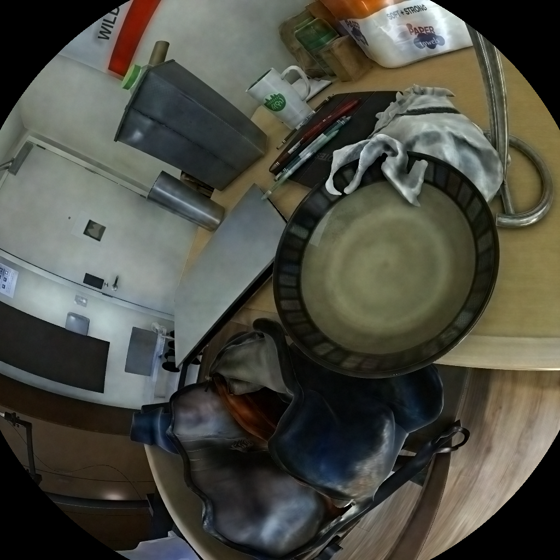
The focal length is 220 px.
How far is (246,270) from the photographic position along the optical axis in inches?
12.28

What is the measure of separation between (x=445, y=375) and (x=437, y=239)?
0.344 meters

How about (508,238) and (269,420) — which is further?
(269,420)

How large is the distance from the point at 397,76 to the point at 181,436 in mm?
689

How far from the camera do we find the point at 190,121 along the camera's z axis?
0.374m

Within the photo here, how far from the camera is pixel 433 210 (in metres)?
0.160

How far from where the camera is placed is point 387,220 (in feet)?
0.663

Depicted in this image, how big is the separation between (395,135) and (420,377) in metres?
0.247

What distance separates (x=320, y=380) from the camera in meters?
0.166

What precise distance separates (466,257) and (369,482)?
181mm

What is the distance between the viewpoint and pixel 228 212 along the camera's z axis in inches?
19.78

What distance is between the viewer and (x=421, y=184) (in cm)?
15.8

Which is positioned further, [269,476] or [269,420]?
[269,420]

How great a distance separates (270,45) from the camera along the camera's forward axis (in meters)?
0.460

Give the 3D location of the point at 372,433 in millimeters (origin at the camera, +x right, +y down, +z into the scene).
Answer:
(71, 117, 128)

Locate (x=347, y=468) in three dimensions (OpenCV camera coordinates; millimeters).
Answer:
(44, 123, 100)

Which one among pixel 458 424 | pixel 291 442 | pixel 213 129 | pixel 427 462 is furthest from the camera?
pixel 213 129

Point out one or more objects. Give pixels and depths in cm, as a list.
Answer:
- bag (269, 402): 30.0 cm
- silver laptop (246, 235): 35.4 cm
- grey bin (198, 147): 44.7 cm
- white towel (472, 152): 11.6 cm
- steel paper towel holder (509, 217): 10.9 cm
- bowl (361, 292): 20.2 cm
